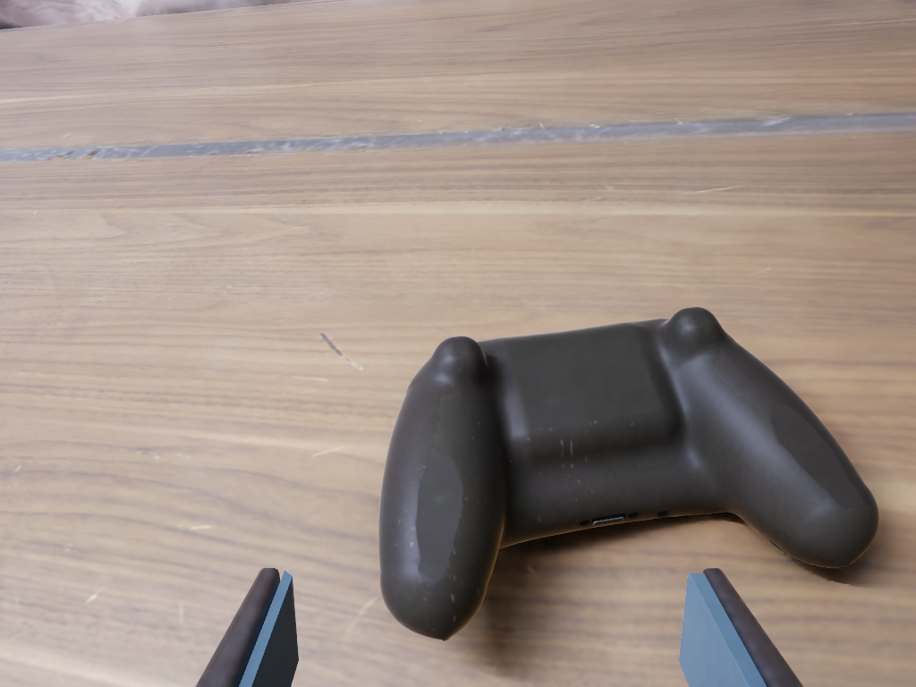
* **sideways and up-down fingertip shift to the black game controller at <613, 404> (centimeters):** 5 to the right and 0 up
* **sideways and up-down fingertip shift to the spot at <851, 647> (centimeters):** 12 to the right and 6 down
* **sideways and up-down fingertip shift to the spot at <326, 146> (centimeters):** 10 to the left and 8 up
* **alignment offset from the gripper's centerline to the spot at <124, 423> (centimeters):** 17 to the left and 4 down
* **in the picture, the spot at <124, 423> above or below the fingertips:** above
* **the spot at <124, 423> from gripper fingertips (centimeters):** 26
